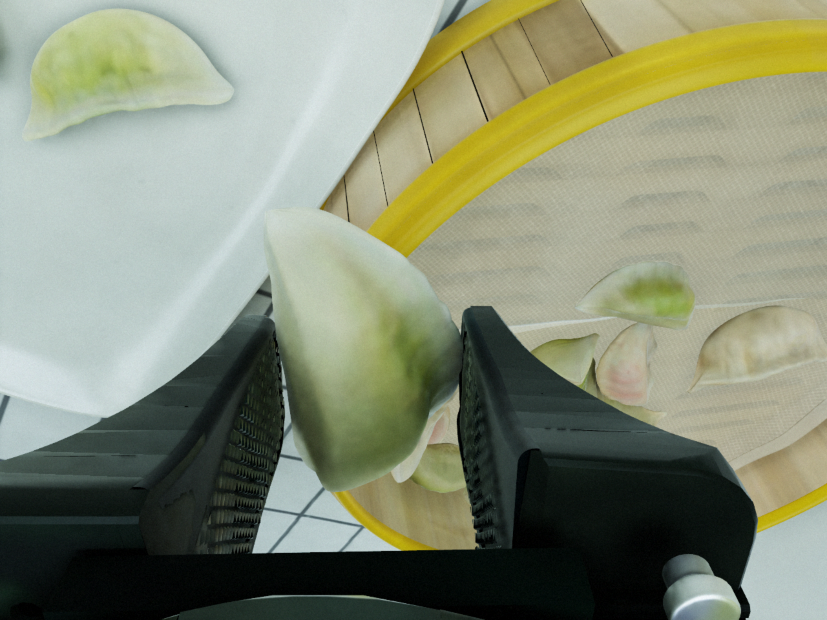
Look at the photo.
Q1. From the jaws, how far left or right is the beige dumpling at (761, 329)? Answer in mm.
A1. Right 146 mm.

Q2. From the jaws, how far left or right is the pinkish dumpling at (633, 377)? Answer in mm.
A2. Right 95 mm.

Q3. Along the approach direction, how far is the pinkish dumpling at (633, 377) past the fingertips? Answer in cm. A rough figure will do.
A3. Roughly 12 cm.

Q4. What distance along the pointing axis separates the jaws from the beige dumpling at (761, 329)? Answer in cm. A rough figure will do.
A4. Roughly 13 cm.

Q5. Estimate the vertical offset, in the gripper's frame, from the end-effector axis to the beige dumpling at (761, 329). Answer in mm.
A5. Down 67 mm.

